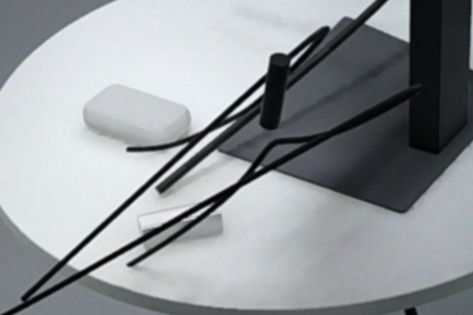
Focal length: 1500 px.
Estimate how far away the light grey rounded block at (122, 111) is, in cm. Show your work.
Physical span ≈ 10.1 cm
Opposite edges: (88, 100), (184, 132)
Span in the image = √((184 - 88)² + (132 - 100)²) = 101 px
Depth = focal length · physical span / span in the image = 1500 · 10.1 / 101 = 150.0 cm
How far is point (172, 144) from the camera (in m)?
1.273
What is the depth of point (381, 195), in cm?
130.0
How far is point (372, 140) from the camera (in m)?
1.368
